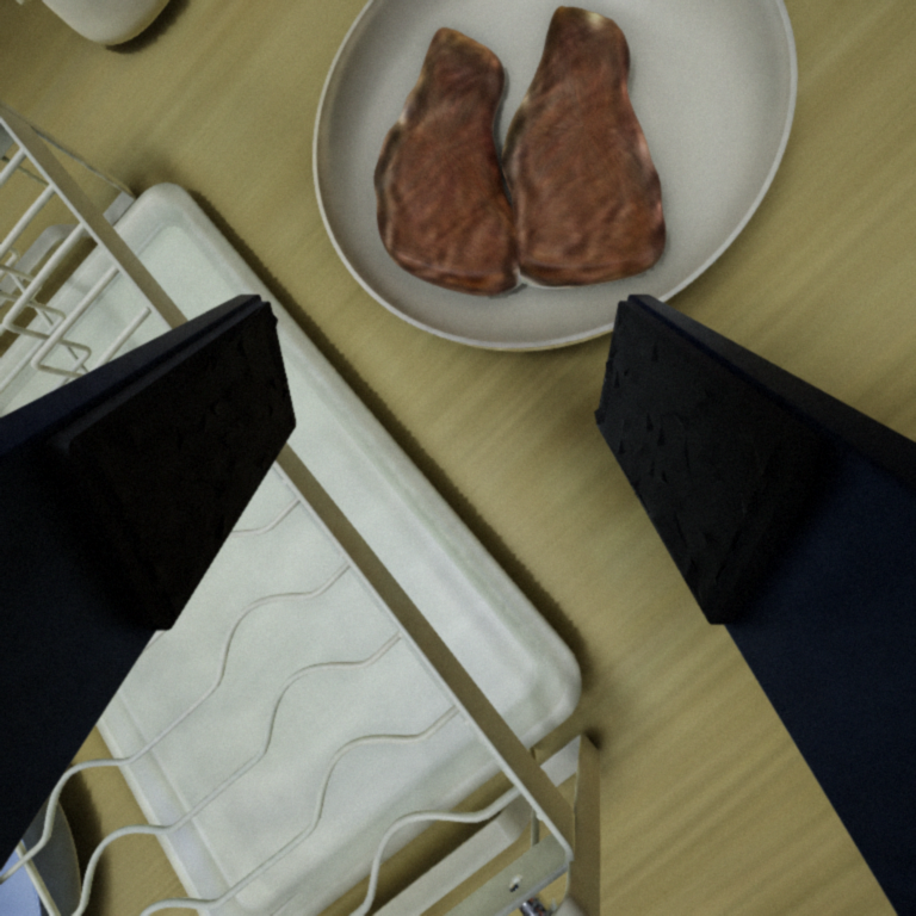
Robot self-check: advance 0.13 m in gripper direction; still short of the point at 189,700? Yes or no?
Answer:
no
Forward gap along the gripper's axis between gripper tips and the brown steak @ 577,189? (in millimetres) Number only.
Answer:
155
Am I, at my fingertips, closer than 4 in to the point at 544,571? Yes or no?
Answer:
no
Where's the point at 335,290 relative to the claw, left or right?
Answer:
left
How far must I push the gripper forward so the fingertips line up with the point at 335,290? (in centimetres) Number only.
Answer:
18.5
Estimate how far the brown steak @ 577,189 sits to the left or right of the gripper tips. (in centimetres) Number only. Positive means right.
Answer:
+5.8
